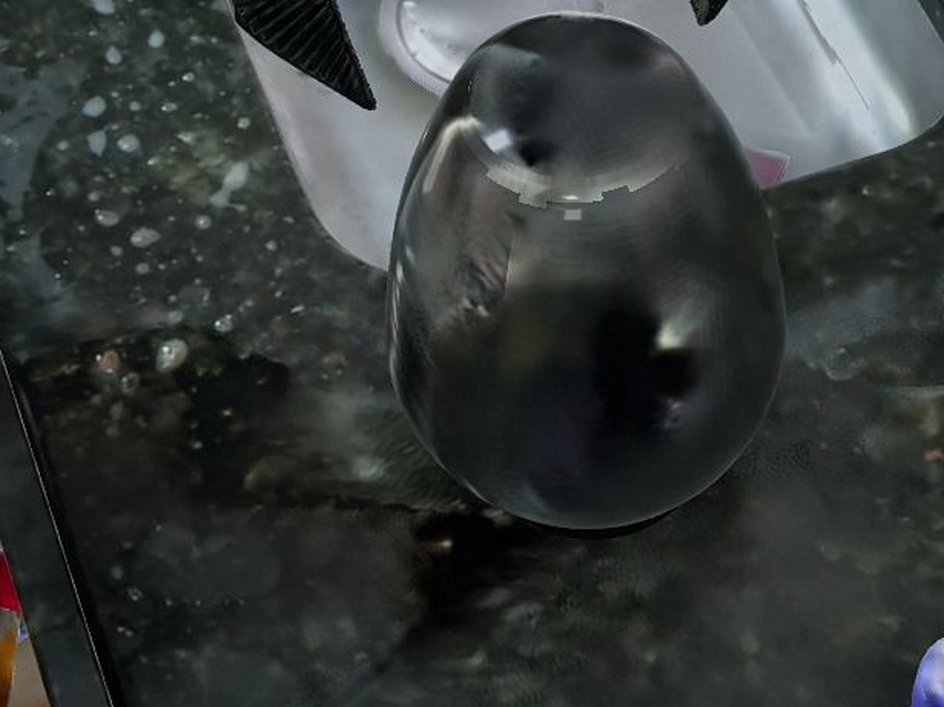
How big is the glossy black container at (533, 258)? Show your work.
Actual span ≈ 18.3 cm
Edges: (585, 11), (585, 539)
Span in pixels = 539 - 11 = 528 px
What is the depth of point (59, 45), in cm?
98.6
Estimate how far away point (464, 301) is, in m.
0.749
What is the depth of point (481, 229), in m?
0.731
